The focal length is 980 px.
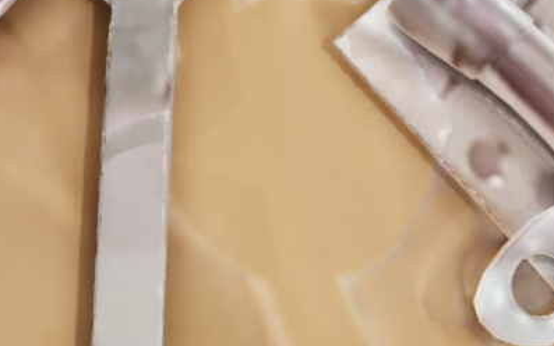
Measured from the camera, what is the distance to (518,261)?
15.2cm

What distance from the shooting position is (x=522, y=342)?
0.498 feet

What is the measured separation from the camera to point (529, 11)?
160 mm

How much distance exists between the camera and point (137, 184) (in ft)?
0.495

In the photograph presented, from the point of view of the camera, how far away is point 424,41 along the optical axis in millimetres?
150

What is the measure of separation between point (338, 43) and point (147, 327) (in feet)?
0.176

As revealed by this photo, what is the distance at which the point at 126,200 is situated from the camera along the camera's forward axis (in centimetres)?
15.1

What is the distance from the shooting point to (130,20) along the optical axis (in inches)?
5.98

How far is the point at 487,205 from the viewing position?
0.517 ft

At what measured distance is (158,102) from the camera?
0.498 ft

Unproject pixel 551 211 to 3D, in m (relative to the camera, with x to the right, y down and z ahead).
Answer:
(0.042, 0.006, 0.153)

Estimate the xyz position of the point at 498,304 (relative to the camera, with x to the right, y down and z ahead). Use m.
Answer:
(0.033, 0.020, 0.152)

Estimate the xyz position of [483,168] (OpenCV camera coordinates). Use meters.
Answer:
(0.032, -0.001, 0.158)
